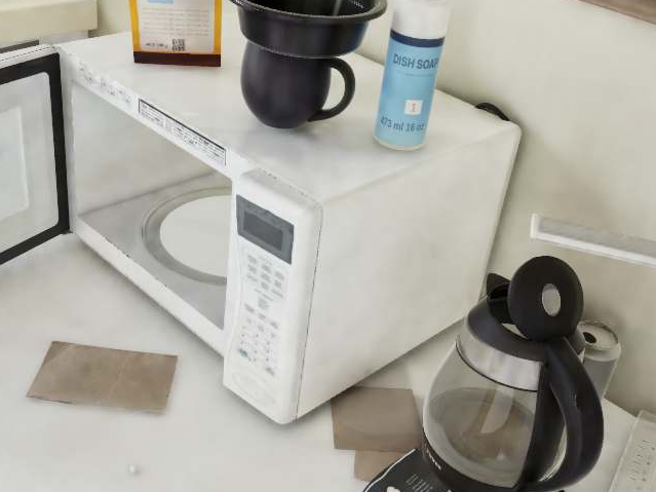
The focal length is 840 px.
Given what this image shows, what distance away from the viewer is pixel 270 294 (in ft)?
3.00

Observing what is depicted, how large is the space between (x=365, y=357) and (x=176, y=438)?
25.2cm

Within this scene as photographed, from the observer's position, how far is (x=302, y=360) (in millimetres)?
955

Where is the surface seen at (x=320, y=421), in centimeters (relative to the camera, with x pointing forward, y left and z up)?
(103.0, 0.9, -21.4)

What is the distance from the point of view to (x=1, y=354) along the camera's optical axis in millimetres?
1063

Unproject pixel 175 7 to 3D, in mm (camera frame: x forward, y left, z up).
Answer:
(1096, 199, 310)

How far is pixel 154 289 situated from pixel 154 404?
0.649 ft

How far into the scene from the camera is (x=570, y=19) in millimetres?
1008

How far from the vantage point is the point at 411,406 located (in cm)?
106.9

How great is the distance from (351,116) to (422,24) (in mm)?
182

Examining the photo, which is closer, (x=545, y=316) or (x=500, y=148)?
(x=545, y=316)

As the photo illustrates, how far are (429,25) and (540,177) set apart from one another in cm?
30.5

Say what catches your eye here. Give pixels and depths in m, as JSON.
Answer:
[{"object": "brown paper sheet", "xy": [129, 382], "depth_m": 1.045}, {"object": "black bowl", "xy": [299, 30], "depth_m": 0.864}, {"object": "blue label soap bottle", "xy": [393, 124], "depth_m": 0.961}, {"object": "black mug", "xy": [281, 99], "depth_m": 0.946}, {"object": "glass electric kettle", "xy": [496, 361], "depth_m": 0.864}]

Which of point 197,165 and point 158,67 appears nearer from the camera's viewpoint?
point 158,67

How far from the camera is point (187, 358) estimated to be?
109.8cm

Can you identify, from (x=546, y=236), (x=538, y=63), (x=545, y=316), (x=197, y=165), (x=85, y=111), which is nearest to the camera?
(x=546, y=236)

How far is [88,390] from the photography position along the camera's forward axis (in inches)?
40.31

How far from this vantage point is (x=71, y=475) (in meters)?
0.92
